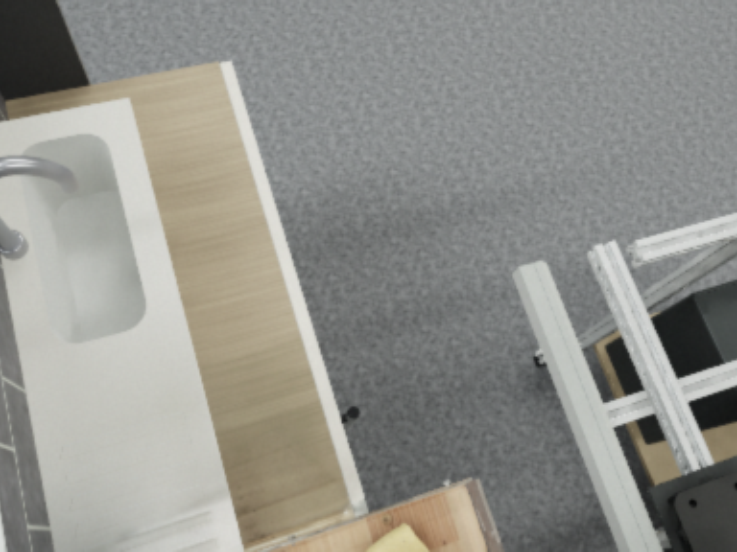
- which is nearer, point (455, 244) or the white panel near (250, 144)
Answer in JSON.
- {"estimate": "white panel near (250, 144)"}
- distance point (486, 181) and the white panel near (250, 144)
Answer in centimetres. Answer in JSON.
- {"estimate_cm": 66}
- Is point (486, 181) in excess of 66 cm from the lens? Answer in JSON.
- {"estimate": true}
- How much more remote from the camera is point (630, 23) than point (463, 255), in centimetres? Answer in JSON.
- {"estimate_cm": 21}
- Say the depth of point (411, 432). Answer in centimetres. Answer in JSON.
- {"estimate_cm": 115}
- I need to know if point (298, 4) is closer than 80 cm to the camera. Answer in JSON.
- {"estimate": false}
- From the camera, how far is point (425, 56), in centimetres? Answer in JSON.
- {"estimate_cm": 139}
